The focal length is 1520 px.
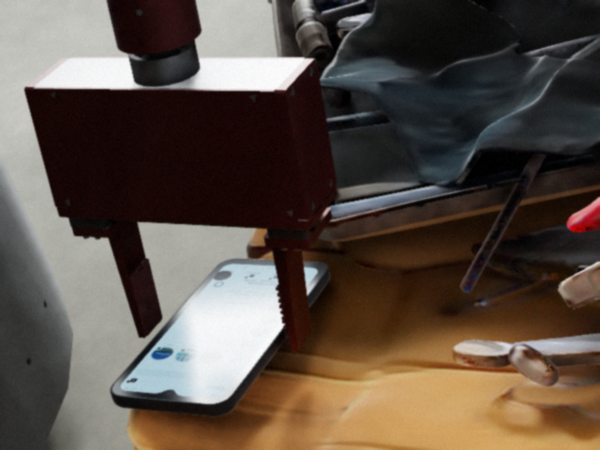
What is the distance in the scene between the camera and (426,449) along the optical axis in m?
0.81

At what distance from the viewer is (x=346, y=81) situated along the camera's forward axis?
1021mm

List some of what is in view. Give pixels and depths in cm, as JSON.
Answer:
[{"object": "dark crumpled cloth", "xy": [463, 107], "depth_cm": 100.2}, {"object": "black smartphone", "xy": [219, 366], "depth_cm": 87.0}]

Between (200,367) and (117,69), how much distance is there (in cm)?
17.6

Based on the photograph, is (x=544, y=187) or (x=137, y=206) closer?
(x=137, y=206)

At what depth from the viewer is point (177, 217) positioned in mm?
854

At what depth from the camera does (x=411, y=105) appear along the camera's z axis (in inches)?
39.64

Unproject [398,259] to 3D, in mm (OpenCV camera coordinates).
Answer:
(63, 22, 964)

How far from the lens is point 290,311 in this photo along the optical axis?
87.1 centimetres

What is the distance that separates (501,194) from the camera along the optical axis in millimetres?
946

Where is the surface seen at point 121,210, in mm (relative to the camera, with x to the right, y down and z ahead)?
(-102, -8, 867)

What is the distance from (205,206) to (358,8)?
0.33 meters

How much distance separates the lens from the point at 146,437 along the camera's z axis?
84.3cm

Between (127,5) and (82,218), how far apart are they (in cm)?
14.9

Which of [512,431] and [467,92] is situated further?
[467,92]

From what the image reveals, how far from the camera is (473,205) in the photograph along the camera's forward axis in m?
0.95

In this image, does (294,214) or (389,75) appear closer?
(294,214)

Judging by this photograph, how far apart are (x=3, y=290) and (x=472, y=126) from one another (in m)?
0.50
